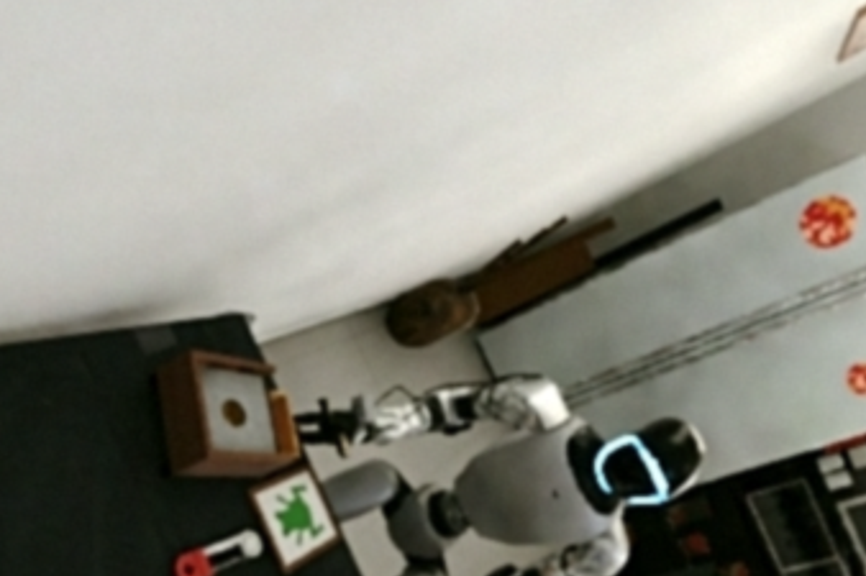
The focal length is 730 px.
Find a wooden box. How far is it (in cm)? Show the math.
Position in the image: (231, 451)
Endpoints: (224, 355), (224, 476)
Span in pixels = 476 - 355 = 121 px
Actual span ≈ 15.7 cm
Distance = focal length × actual span / span in pixels = 730 × 15.7 / 121 = 94.7 cm
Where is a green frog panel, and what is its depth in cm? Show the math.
Position in the image: (288, 513)
Endpoints: (276, 477), (311, 557)
Span in pixels = √((311 - 276)² + (557 - 477)²) = 87 px
Actual span ≈ 12.9 cm
Distance = focal length × actual span / span in pixels = 730 × 12.9 / 87 = 108.2 cm
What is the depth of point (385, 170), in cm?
97.4
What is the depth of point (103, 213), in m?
0.659
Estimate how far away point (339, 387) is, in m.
2.546
